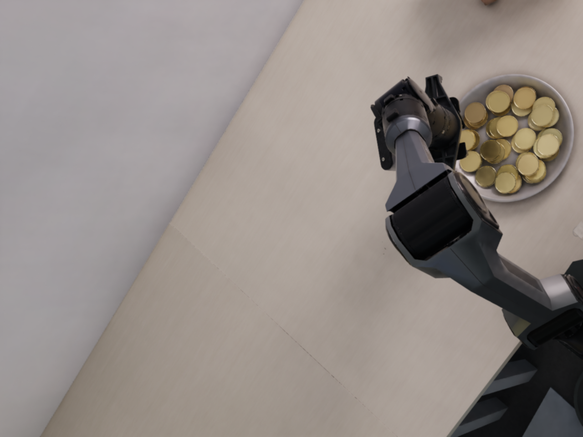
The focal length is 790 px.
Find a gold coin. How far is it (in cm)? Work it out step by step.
Pixel: (497, 101)
Edges: (491, 110), (506, 94)
Size in pixels = sqrt((506 - 491)^2 + (110 - 94)^2) = 22 px
True size: about 3.4 cm
Distance from the camera = focal length * true size / size in pixels = 790 * 3.4 / 22 = 122.1 cm
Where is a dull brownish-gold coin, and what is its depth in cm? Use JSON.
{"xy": [474, 111], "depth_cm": 126.1}
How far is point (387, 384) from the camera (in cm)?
130.1
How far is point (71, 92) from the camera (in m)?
1.198
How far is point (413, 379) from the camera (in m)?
1.279
